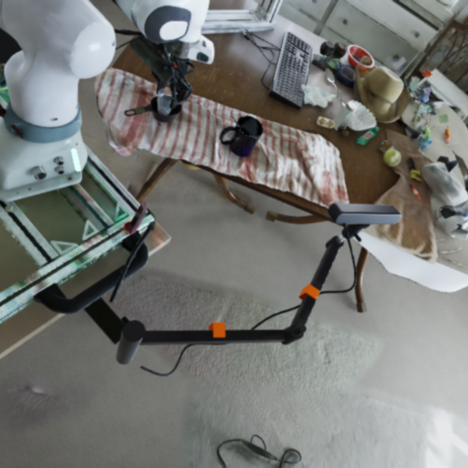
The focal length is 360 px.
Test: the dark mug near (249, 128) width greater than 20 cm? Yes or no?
No.

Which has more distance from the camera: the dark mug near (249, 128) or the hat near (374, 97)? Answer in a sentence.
The hat, it's more distant.

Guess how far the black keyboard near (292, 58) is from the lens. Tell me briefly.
About 147 cm.

